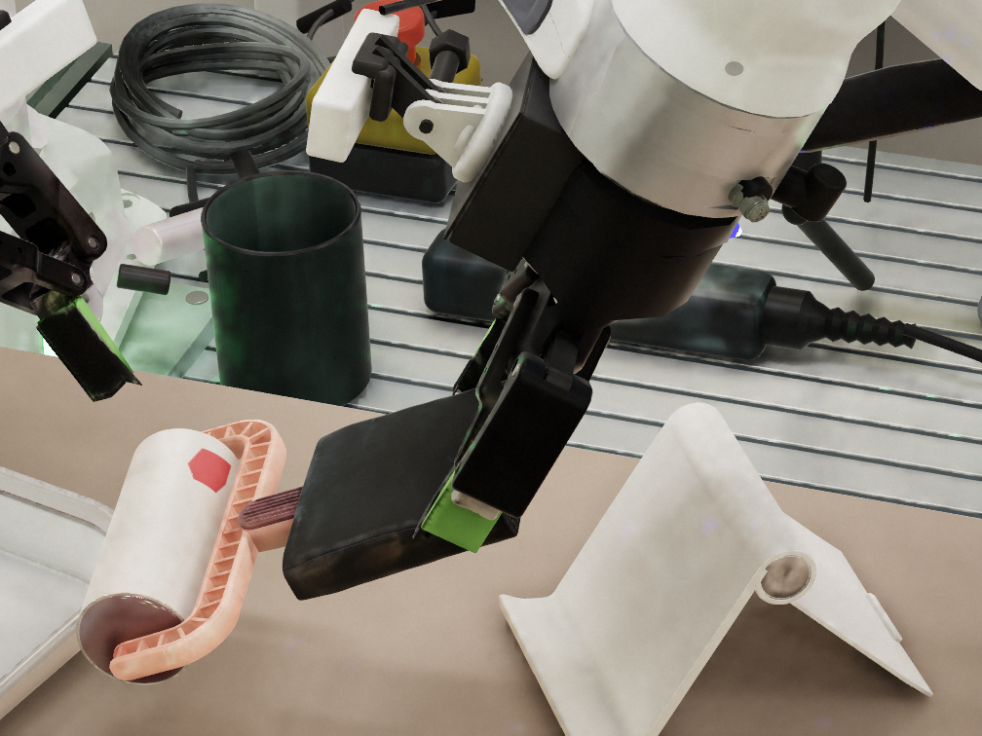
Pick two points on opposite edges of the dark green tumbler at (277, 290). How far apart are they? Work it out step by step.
Actual span: about 7.8 cm
Edges: (210, 295), (366, 284)
Apparent span = sqrt((366 - 210)^2 + (295 - 284)^2) = 156 px
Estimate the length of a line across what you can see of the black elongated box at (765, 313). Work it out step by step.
Actual span: about 4.2 cm
Edges: (759, 356), (771, 274)
Apparent span = sqrt((771 - 759)^2 + (356 - 274)^2) = 83 px
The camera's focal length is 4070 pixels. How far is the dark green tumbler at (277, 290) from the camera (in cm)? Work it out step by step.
Distance from the camera = focal length * actual span / apparent span = 4070 * 7.8 / 156 = 203.5 cm
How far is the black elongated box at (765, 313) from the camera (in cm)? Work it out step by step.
Distance from the camera = focal length * actual span / apparent span = 4070 * 4.2 / 83 = 206.0 cm
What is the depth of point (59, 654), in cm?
162.4
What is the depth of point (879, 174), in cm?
221.2
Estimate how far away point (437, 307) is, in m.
2.111
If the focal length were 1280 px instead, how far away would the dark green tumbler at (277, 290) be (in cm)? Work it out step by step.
Distance from the camera = focal length * actual span / apparent span = 1280 * 7.8 / 156 = 64.0 cm
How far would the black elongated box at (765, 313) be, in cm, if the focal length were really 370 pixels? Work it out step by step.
Distance from the camera = focal length * actual span / apparent span = 370 * 4.2 / 83 = 18.7 cm
